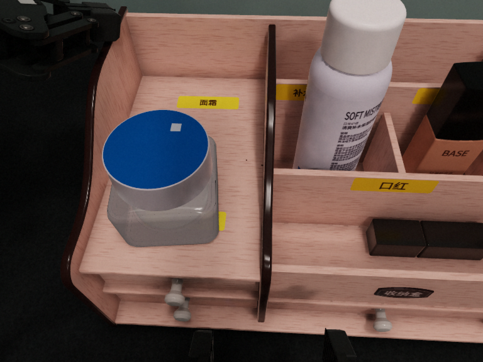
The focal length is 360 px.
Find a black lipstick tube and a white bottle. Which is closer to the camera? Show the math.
Black lipstick tube: at (416, 234), depth ≈ 24.1 cm
White bottle: at (348, 115), depth ≈ 19.6 cm
Comparison: 19.6 < 24.1
Answer: white bottle
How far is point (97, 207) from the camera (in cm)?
22.9
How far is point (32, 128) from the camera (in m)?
0.392
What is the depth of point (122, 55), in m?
0.261
